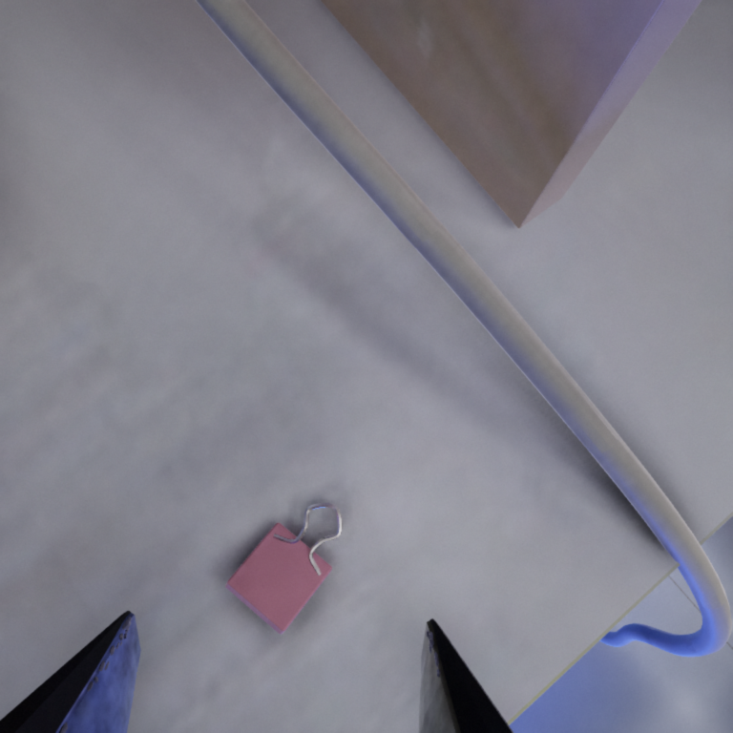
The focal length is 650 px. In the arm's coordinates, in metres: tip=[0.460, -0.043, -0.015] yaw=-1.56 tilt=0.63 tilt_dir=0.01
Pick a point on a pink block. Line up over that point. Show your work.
Pink block: pixel (281, 571)
Where the gripper would land: (300, 609)
Gap right in the image ≈ -0.004 m
Gap up in the image ≈ 0.009 m
Image right, in the arm's axes = (cos(yaw), sin(yaw)) = (cos(-1.56), sin(-1.56)) = (0.011, -1.000)
Image up, in the arm's axes = (-sin(yaw), cos(yaw)) = (1.000, 0.011)
Move = gap right · image right + gap up · image up = -0.004 · (0.011, -1.000) + 0.009 · (1.000, 0.011) = (0.009, 0.004) m
Target = tip + move = (0.460, -0.043) + (0.009, 0.004) = (0.469, -0.039) m
Length of the move = √(0.009² + 0.004²) = 0.010 m
Lined up before the move (within 0.02 m)? 0.010 < 0.02, so yes
